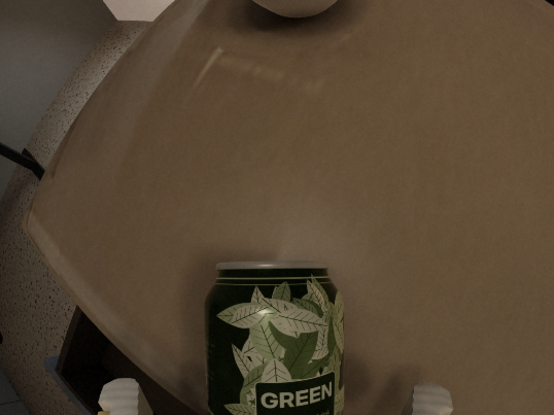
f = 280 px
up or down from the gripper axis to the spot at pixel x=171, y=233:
Up.
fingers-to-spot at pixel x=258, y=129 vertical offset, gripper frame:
Up 4 in.
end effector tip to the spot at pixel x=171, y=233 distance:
5 in.
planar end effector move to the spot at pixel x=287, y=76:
Right 0 in; up 6 in.
